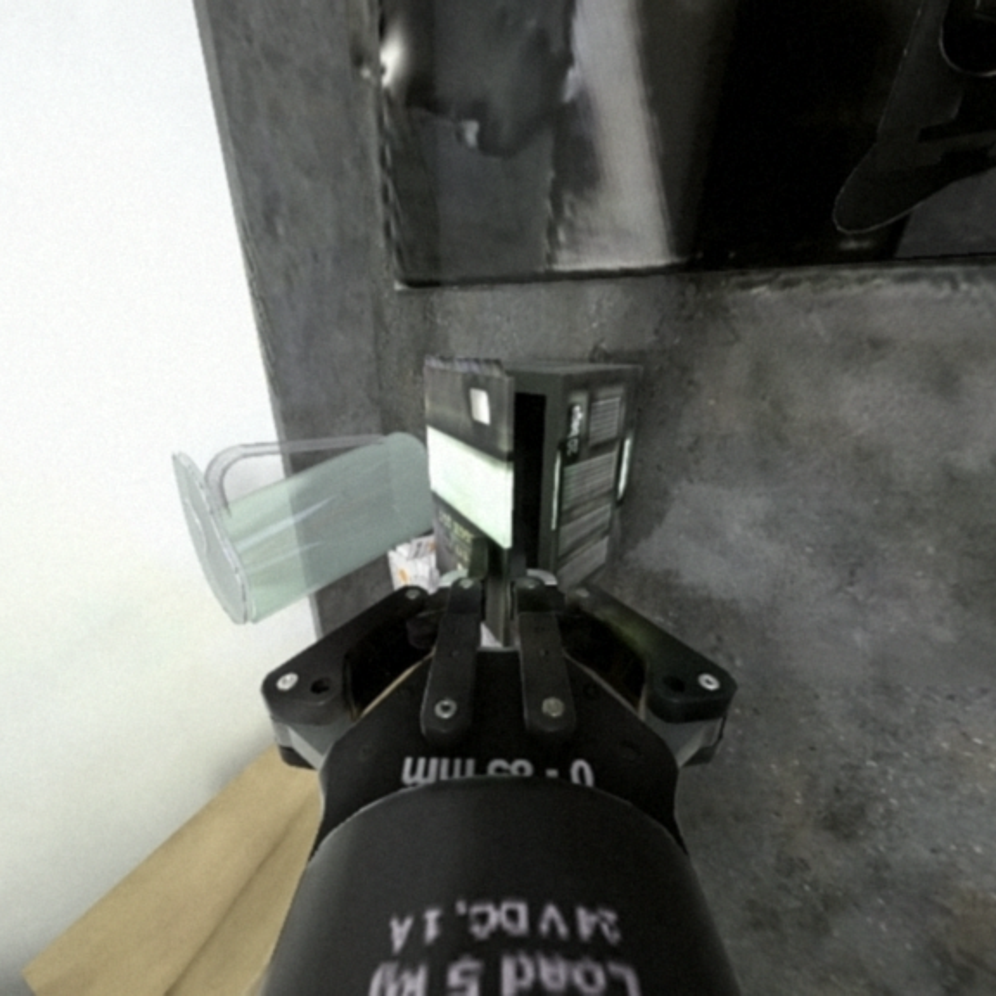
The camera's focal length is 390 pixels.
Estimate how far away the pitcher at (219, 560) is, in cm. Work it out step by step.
Actual span ≈ 12.9 cm
Edges: (173, 451), (246, 624)
Span in the image = √((246 − 173)² + (624 − 451)²) = 188 px
Depth = focal length × actual span / span in the image = 390 × 12.9 / 188 = 26.8 cm
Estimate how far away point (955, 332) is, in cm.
14.5
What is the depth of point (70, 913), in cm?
34.9
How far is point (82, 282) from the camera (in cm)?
25.1
